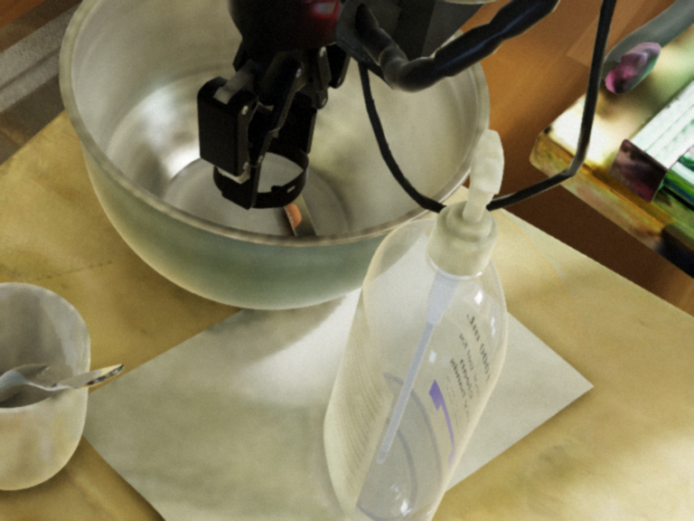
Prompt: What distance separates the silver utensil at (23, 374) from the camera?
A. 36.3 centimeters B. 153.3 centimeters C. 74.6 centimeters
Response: C

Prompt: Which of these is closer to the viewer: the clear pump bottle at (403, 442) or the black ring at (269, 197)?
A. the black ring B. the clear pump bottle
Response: B

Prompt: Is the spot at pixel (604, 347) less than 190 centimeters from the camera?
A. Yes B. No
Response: A

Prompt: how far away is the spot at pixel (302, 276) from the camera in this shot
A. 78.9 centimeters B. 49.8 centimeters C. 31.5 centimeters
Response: A

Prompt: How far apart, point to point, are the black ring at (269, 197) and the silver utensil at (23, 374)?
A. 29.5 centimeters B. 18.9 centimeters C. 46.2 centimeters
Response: B

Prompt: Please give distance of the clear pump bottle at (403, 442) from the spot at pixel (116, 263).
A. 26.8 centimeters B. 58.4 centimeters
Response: A

